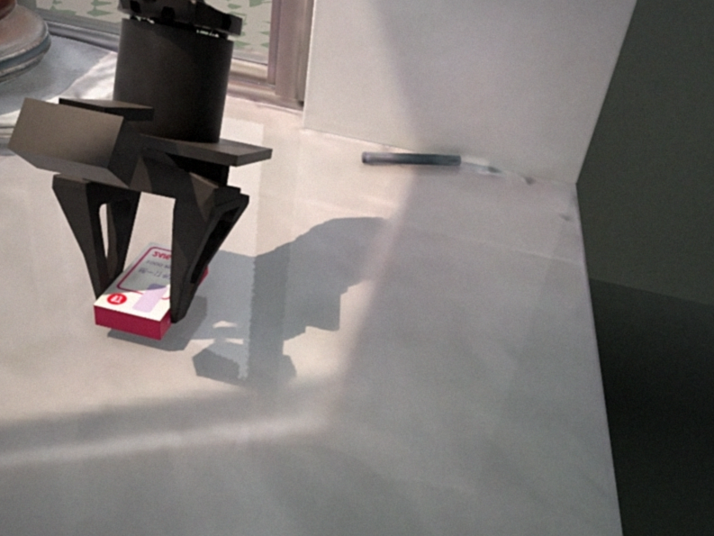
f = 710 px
(1) Distance of the staple box near (143, 312) from the lens?
A) 37.8 cm
B) 18.1 cm
Solution: A
(2) Quick one: depth of pixel (95, 77)?
A) 32.2 cm
B) 65.4 cm
C) 133.1 cm
Solution: B
(3) Depth estimate for the dark rod near (369, 158), please.
A) 61.7 cm
B) 28.7 cm
C) 19.6 cm
D) 42.1 cm
Solution: A
(4) Is the separation between pixel (639, 228) and the camera under 300 cm?
A) No
B) Yes
Solution: B
(5) i need the depth for pixel (189, 257)
A) 25.5 cm
B) 18.1 cm
C) 36.1 cm
D) 51.1 cm
Solution: C
(6) Compute the depth of pixel (185, 17) in camera coordinates.
A) 15.8 cm
B) 67.3 cm
C) 7.7 cm
D) 32.6 cm
Solution: D
